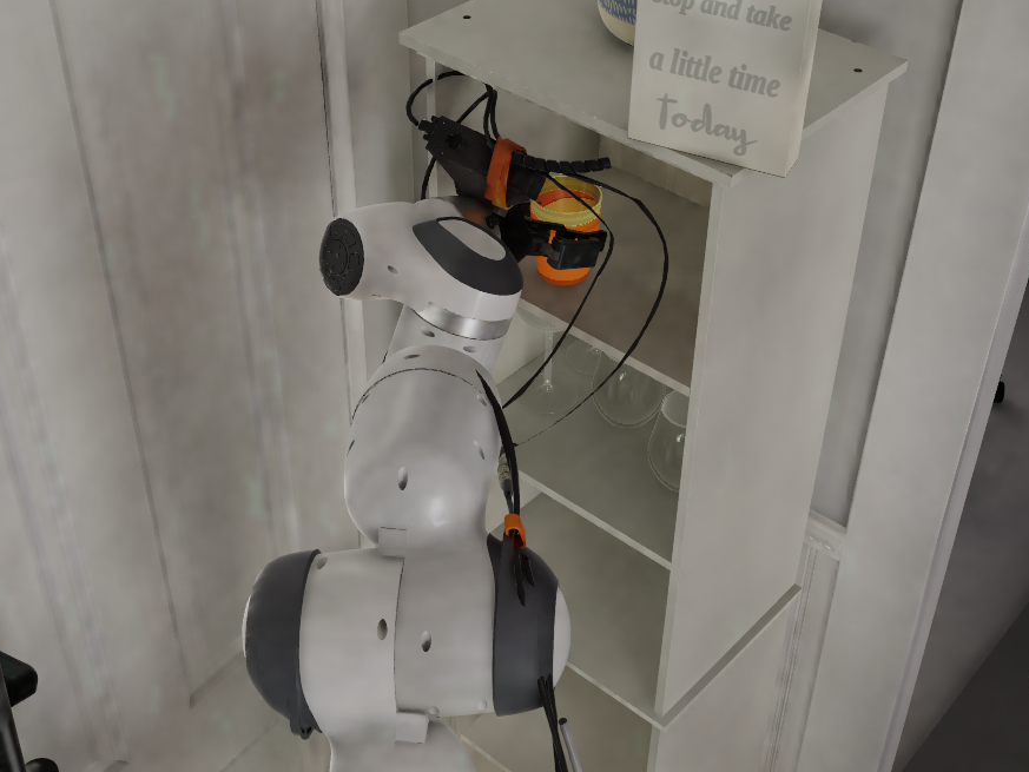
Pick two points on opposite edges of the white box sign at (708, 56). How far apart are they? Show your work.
Real size ≈ 15.1 cm
Edges: (634, 45), (810, 72)
Size in the image = √((810 − 634)² + (72 − 45)²) = 178 px
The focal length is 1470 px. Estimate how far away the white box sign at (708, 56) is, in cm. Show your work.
Distance = focal length × real size / size in the image = 1470 × 15.1 / 178 = 124.7 cm
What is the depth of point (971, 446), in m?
1.703
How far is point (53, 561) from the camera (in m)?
1.583
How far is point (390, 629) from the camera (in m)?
0.938
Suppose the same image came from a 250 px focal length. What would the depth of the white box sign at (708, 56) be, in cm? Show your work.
Distance = focal length × real size / size in the image = 250 × 15.1 / 178 = 21.2 cm
